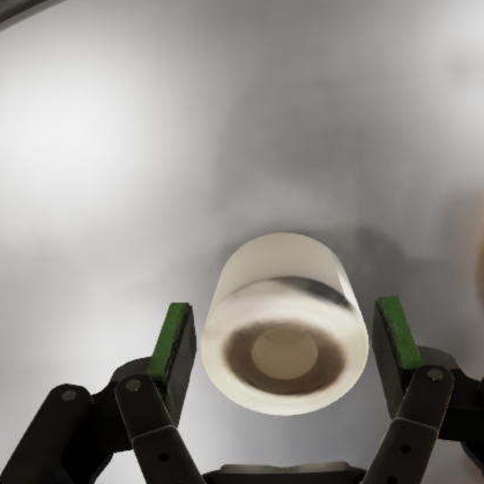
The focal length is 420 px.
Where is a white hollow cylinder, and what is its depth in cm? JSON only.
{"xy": [310, 333], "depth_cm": 13.4}
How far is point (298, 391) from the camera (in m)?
0.141
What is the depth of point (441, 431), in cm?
10.4
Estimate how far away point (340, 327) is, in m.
0.133
